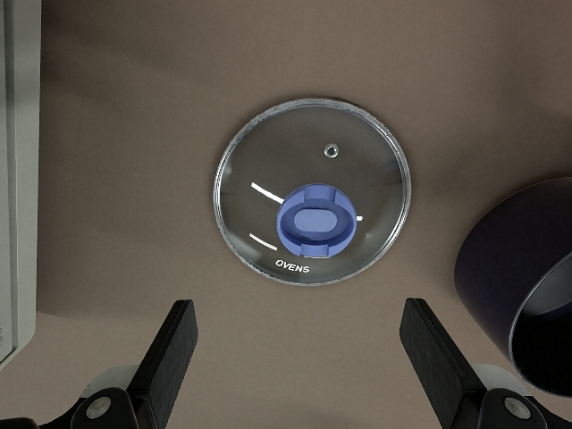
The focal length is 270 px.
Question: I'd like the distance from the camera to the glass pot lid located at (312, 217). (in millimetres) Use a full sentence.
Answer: The distance from the camera to the glass pot lid located at (312, 217) is 205 mm.

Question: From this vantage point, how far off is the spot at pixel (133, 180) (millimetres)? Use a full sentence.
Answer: From the lens, the spot at pixel (133, 180) is about 236 mm away.

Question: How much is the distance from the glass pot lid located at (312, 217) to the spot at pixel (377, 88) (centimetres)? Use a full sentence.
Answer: The distance of the glass pot lid located at (312, 217) from the spot at pixel (377, 88) is about 11.1 cm.

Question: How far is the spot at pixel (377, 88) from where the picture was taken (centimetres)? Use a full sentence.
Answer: The depth of the spot at pixel (377, 88) is 20.8 cm.

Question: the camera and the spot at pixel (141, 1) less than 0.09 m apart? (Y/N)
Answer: N

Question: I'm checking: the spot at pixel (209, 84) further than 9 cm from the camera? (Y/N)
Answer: Y

